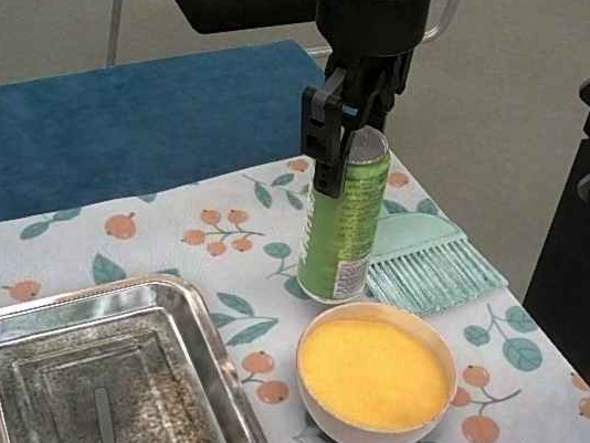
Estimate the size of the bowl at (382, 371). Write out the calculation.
Real size ≈ 12.0 cm
Opposite edges: (315, 317), (429, 430)
Size in the image = √((429 - 315)² + (430 - 317)²) = 161 px
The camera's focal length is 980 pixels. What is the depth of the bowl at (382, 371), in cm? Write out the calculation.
Distance = focal length · real size / size in the image = 980 · 12.0 / 161 = 73.0 cm
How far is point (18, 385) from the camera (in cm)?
70.5
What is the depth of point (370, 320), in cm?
75.3
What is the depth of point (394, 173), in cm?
96.6
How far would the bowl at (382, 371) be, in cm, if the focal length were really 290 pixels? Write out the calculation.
Distance = focal length · real size / size in the image = 290 · 12.0 / 161 = 21.6 cm
